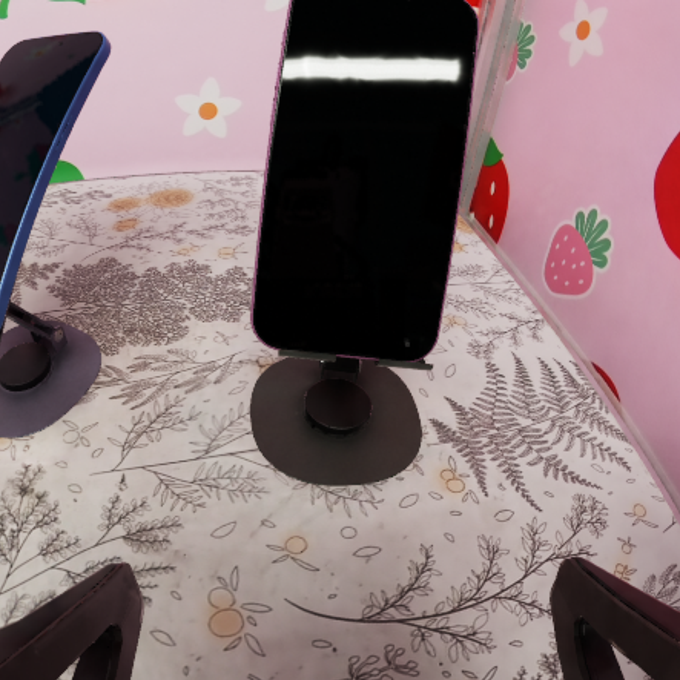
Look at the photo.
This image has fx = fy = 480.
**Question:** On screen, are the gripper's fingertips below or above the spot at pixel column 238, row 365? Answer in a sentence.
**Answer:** The gripper's fingertips appear below the spot at pixel column 238, row 365 in the image.

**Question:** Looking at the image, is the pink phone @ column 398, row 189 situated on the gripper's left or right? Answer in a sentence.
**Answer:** With the gripper as reference, the pink phone @ column 398, row 189 sits to the right.

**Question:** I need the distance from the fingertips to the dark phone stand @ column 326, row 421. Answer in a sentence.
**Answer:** The gap between the jaw tips and the dark phone stand @ column 326, row 421 is about 131mm.

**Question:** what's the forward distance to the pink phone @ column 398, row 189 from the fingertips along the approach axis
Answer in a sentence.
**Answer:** Measured along the approach axis, the fingertips are short of the pink phone @ column 398, row 189 by 106mm.

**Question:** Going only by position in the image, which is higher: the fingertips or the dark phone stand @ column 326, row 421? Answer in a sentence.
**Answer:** The dark phone stand @ column 326, row 421 is higher in the image.

